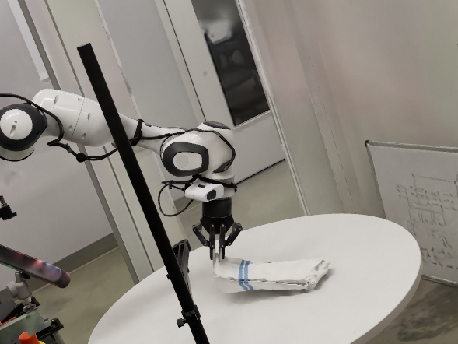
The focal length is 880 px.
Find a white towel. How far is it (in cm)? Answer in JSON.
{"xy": [233, 275], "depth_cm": 220.5}
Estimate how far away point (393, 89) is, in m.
3.309
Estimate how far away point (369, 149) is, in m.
3.556
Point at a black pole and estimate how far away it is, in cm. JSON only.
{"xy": [155, 224], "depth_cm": 175.9}
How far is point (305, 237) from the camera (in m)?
2.493
